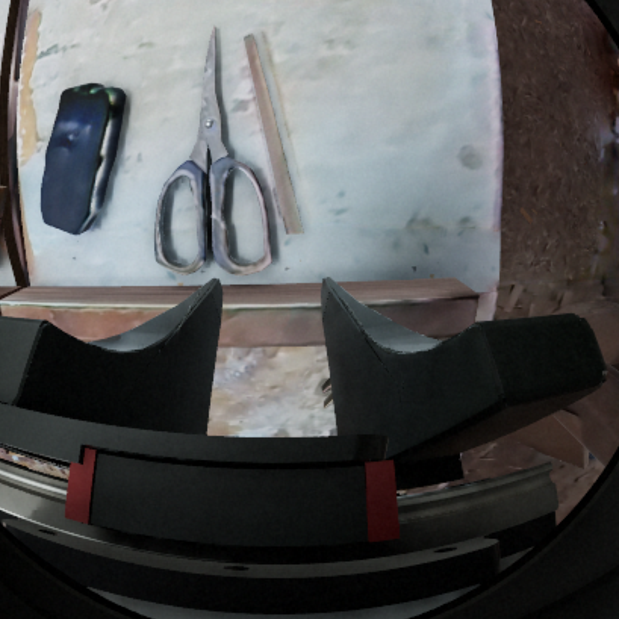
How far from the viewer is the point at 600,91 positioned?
0.90m

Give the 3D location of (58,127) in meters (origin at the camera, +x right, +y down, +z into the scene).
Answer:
(-0.191, -0.132, 0.202)

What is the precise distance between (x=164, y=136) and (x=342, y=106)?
13.7 cm

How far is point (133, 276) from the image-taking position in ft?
0.89

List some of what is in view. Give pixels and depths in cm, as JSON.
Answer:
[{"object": "grey scissors", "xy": [217, 176], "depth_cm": 23.7}, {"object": "thin wooden stick", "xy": [265, 99], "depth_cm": 22.7}, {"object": "black case", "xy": [80, 179], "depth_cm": 22.0}]

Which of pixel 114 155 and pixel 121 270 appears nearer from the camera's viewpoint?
pixel 114 155

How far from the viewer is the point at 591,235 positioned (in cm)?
109.4

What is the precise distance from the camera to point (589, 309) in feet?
3.62

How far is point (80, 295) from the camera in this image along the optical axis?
0.807 feet

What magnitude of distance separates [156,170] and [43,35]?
180 mm

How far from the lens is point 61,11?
180 millimetres

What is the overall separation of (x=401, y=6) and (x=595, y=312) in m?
1.34

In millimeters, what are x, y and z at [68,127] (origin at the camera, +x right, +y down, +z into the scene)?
(-180, -131, 204)

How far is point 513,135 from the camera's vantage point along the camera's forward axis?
3.129 feet

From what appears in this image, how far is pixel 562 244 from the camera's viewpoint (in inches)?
43.06

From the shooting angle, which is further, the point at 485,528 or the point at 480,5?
the point at 480,5

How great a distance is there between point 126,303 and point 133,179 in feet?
0.32

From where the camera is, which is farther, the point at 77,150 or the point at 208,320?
the point at 77,150
